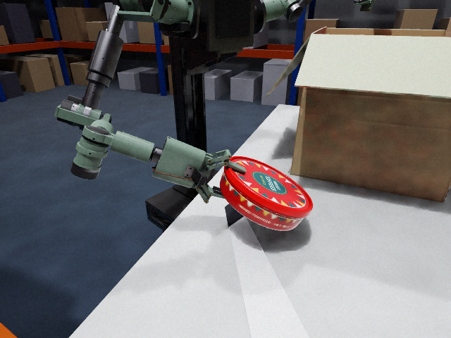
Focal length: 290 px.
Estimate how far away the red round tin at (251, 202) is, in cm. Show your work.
Actual span ≈ 20.2 cm
Opposite edges: (219, 183), (293, 228)
Span in pixels = √((293 − 219)² + (228 − 183)²) = 87 px
Distance = focal length × actual span ÷ span in pixels = 290 × 20.2 ÷ 87 = 67.3 cm
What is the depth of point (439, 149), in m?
0.870
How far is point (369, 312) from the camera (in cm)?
58.9
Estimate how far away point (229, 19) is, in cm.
113.9
